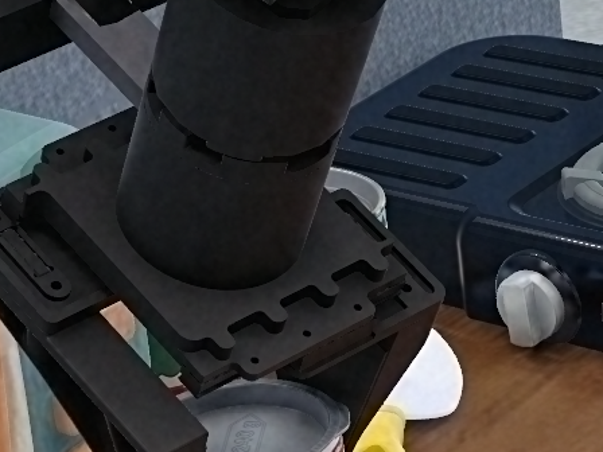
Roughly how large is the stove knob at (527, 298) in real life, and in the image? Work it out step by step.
True span ~ 2.7 cm
Opposite edges: (517, 272), (543, 338)
Apparent span = sqrt((543 - 517)**2 + (338 - 272)**2) = 71 px
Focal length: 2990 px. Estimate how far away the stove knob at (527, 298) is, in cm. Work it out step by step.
Depth = focal length * true span / apparent span = 2990 * 2.7 / 71 = 113.7 cm
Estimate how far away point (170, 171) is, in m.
0.832
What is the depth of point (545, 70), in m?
1.261
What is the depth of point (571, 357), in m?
1.121
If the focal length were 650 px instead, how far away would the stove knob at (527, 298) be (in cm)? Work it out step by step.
Depth = focal length * true span / apparent span = 650 * 2.7 / 71 = 24.7 cm
